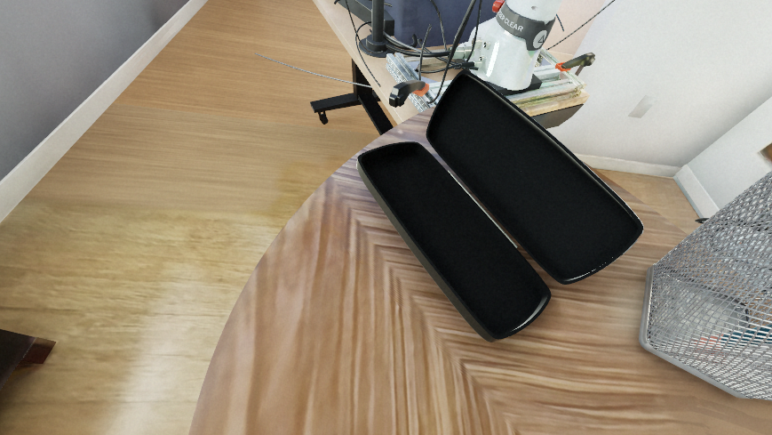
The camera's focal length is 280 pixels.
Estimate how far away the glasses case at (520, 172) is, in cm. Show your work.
True span ≈ 16.3 cm
Endpoints: (442, 94), (611, 263)
Span in pixels = √((611 − 442)² + (263 − 94)²) = 239 px
Depth = focal length × true span ÷ span in pixels = 280 × 16.3 ÷ 239 = 19.1 cm
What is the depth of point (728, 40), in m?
1.28
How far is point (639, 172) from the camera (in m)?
1.96
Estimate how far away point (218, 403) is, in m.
0.14
